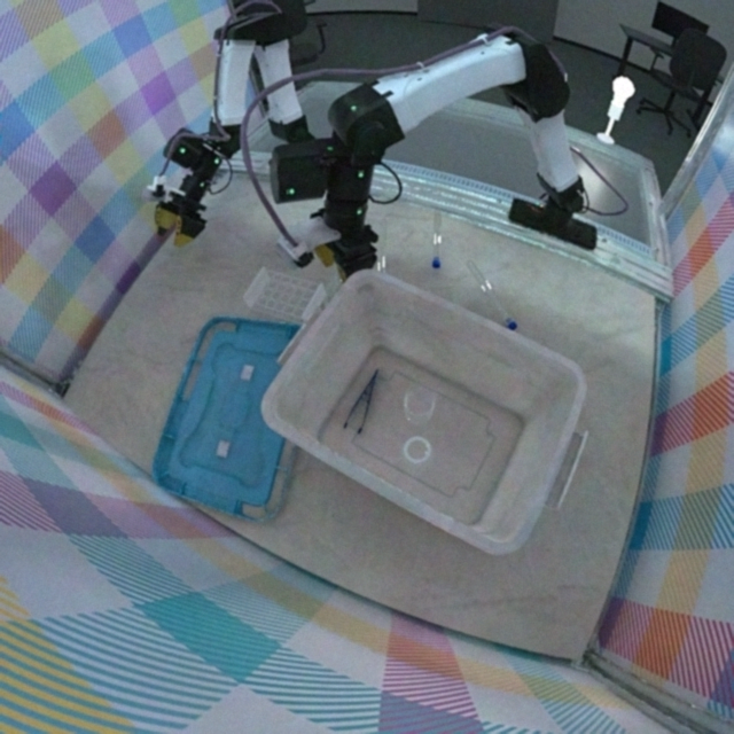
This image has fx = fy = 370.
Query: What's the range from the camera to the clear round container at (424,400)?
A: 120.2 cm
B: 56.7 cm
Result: B
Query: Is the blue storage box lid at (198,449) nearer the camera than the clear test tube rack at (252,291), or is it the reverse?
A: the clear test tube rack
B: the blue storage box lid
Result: B
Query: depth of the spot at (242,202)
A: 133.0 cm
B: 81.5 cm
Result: B
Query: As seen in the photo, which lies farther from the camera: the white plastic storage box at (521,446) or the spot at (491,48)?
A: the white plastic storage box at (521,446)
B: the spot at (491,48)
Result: A
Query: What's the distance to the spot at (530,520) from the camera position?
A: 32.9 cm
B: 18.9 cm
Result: A
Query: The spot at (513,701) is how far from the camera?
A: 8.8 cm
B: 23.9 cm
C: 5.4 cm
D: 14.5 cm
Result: B
